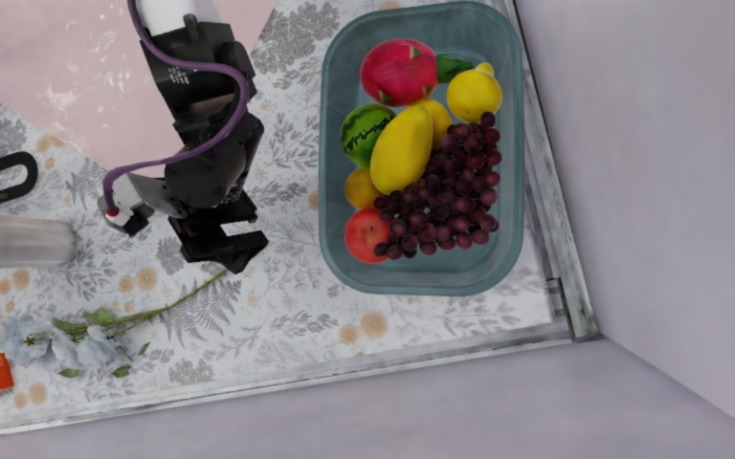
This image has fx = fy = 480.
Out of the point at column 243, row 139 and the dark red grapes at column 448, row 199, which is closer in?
point at column 243, row 139
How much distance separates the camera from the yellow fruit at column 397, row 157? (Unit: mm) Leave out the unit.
581
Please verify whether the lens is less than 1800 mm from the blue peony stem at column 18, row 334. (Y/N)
Y.
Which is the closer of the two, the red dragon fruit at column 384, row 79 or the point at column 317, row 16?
red dragon fruit at column 384, row 79
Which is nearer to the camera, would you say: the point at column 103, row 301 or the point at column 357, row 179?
point at column 357, row 179
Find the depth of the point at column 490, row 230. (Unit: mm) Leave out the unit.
586
